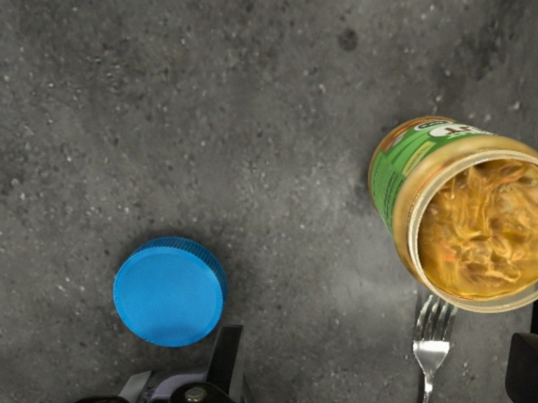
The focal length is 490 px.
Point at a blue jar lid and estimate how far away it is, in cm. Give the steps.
Pixel: (175, 302)
Opposite edges: (132, 331), (211, 252)
Size in pixels = √((211 − 132)² + (331 − 252)²) = 112 px
True size ≈ 7.4 cm
Depth = focal length × true size / size in pixels = 490 × 7.4 / 112 = 32.4 cm
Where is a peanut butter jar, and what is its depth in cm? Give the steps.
Pixel: (441, 225)
Opposite edges: (444, 299), (497, 135)
Size in pixels = √((497 − 444)² + (299 − 135)²) = 172 px
True size ≈ 7.2 cm
Depth = focal length × true size / size in pixels = 490 × 7.2 / 172 = 20.5 cm
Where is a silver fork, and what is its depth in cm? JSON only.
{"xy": [434, 357], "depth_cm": 34.3}
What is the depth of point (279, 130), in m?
0.301
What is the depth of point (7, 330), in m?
0.346
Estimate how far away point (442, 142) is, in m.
0.213
